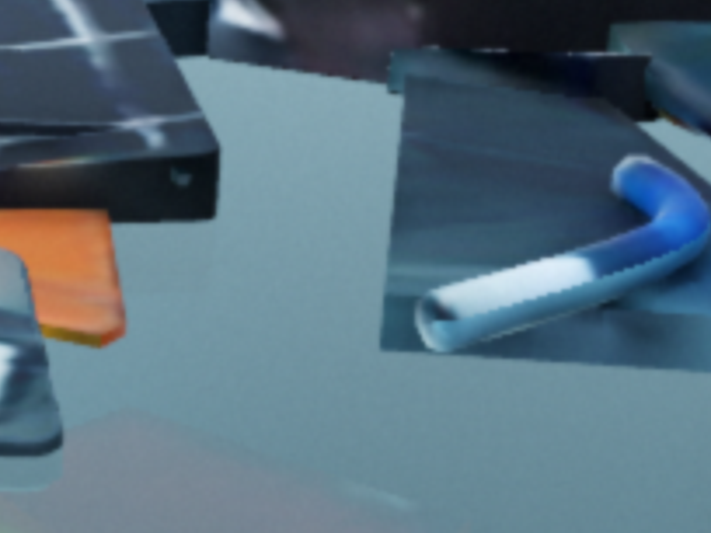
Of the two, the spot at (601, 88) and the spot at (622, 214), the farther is the spot at (601, 88).
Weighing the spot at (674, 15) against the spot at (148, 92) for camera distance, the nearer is the spot at (148, 92).
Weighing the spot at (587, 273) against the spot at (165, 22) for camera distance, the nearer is the spot at (587, 273).
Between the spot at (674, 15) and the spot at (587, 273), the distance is 22.7 centimeters.
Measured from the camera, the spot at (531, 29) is 52.3 centimeters away.
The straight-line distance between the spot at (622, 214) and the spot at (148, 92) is 10.5 centimeters.
